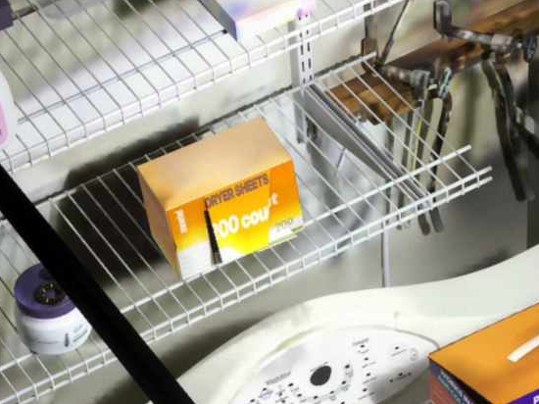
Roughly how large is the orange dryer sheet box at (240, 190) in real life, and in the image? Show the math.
True span ≈ 21.3 cm
Endpoints: (149, 228), (293, 169)
Apparent span = sqrt((293 - 149)^2 + (228 - 169)^2) = 156 px
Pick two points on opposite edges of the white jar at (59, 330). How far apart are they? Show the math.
True span ≈ 9.5 cm
Endpoints: (15, 325), (88, 334)
Apparent span = sqrt((88 - 15)^2 + (334 - 325)^2) = 74 px
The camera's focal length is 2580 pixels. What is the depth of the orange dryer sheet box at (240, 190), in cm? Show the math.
Distance from the camera = focal length * true span / apparent span = 2580 * 21.3 / 156 = 352.3 cm
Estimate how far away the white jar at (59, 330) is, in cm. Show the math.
Distance from the camera = focal length * true span / apparent span = 2580 * 9.5 / 74 = 331.2 cm
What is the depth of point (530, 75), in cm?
399.3
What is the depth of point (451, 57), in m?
3.805
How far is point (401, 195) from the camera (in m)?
4.000
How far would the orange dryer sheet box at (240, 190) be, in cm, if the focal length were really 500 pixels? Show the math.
Distance from the camera = focal length * true span / apparent span = 500 * 21.3 / 156 = 68.3 cm
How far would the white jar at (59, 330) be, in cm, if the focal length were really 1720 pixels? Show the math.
Distance from the camera = focal length * true span / apparent span = 1720 * 9.5 / 74 = 220.8 cm
